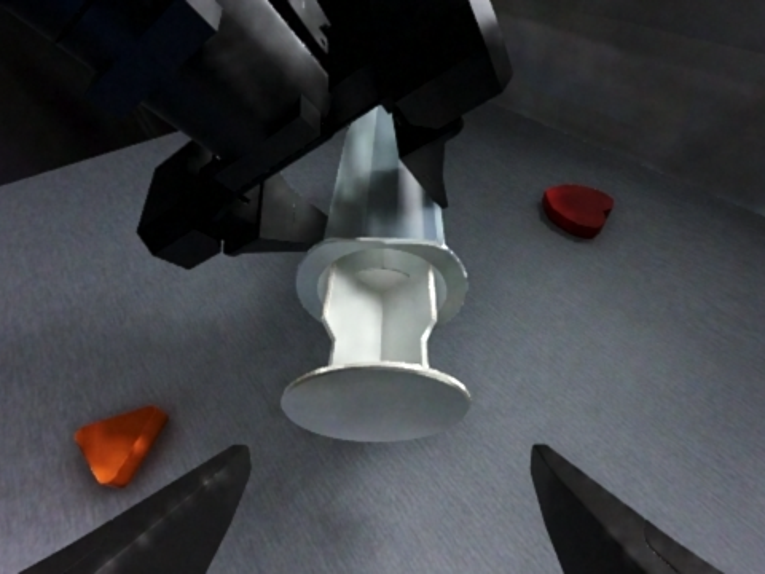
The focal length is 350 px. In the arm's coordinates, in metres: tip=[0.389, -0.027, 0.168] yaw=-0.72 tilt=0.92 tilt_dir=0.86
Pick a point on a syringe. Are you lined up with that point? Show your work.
Syringe: pixel (364, 257)
Spot straight below the gripper: (401, 506)
Offset right in the image: about -0.018 m
Offset up in the image: about 0.096 m
Image right, in the arm's axes = (cos(yaw), sin(yaw)) = (cos(-0.72), sin(-0.72)) = (0.752, -0.659)
Image up, in the arm's axes = (-sin(yaw), cos(yaw)) = (0.659, 0.752)
Move = offset right * image right + offset up * image up = -0.018 * (0.752, -0.659) + 0.096 * (0.659, 0.752) = (0.050, 0.084) m
New position = tip + move = (0.389, -0.027) + (0.050, 0.084) = (0.439, 0.057) m
Distance to move = sqrt(0.050^2 + 0.084^2) = 0.098 m
Lined up (within 0.02 m)? 0.098 >= 0.02, so no
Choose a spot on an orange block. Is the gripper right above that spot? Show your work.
Orange block: pixel (120, 452)
Spot straight below the gripper: (401, 506)
Offset right in the image: about -0.147 m
Offset up in the image: about 0.022 m
Image right, in the arm's axes = (cos(yaw), sin(yaw)) = (cos(-0.72), sin(-0.72)) = (0.752, -0.659)
Image up, in the arm's axes = (-sin(yaw), cos(yaw)) = (0.659, 0.752)
Move = offset right * image right + offset up * image up = -0.147 * (0.752, -0.659) + 0.022 * (0.659, 0.752) = (-0.096, 0.113) m
New position = tip + move = (0.389, -0.027) + (-0.096, 0.113) = (0.293, 0.086) m
Distance to move = sqrt((-0.096)^2 + 0.113^2) = 0.148 m
Lined up (within 0.02 m)? 0.148 >= 0.02, so no
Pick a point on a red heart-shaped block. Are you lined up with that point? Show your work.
Red heart-shaped block: pixel (572, 212)
Spot straight below the gripper: (401, 506)
Offset right in the image: about 0.147 m
Offset up in the image: about 0.221 m
Image right, in the arm's axes = (cos(yaw), sin(yaw)) = (cos(-0.72), sin(-0.72)) = (0.752, -0.659)
Image up, in the arm's axes = (-sin(yaw), cos(yaw)) = (0.659, 0.752)
Move = offset right * image right + offset up * image up = 0.147 * (0.752, -0.659) + 0.221 * (0.659, 0.752) = (0.256, 0.069) m
New position = tip + move = (0.389, -0.027) + (0.256, 0.069) = (0.645, 0.042) m
Distance to move = sqrt(0.256^2 + 0.069^2) = 0.265 m
Lined up (within 0.02 m)? 0.265 >= 0.02, so no
